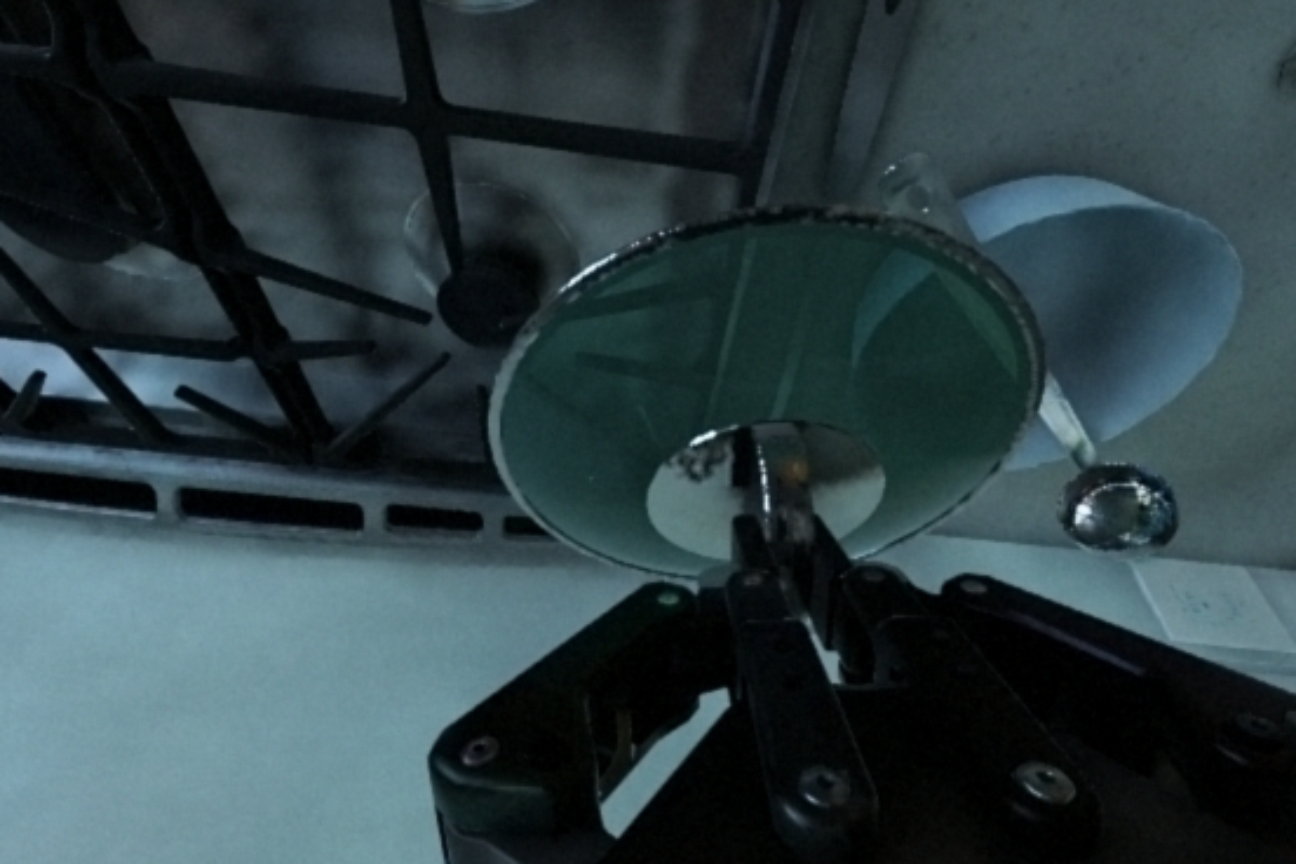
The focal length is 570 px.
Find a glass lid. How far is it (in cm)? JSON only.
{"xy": [686, 346], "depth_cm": 14.2}
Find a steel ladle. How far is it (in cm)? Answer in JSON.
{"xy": [1123, 496], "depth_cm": 35.3}
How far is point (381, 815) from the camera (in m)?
0.368
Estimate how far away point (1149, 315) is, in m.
0.316
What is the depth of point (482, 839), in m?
0.075
